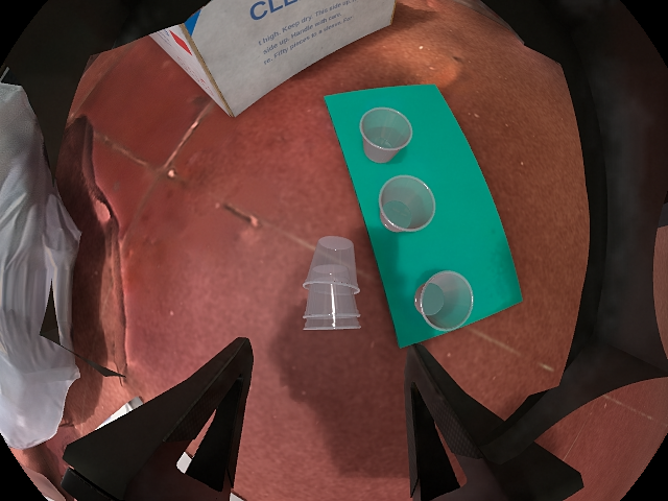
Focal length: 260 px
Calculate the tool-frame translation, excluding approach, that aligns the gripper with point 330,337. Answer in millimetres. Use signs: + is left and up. +3, -74
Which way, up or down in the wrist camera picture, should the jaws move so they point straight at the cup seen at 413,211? up
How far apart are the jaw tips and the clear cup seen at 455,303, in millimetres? 125
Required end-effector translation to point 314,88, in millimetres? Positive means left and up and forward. +24, +116, +217
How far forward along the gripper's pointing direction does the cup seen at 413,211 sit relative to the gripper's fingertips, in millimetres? 128
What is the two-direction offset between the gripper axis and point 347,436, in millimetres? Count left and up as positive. -13, -148
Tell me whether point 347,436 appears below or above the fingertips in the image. below
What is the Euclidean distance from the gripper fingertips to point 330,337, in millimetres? 104
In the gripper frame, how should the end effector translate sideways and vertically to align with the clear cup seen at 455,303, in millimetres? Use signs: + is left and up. -92, -39
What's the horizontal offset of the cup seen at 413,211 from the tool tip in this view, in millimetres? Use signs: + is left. -63
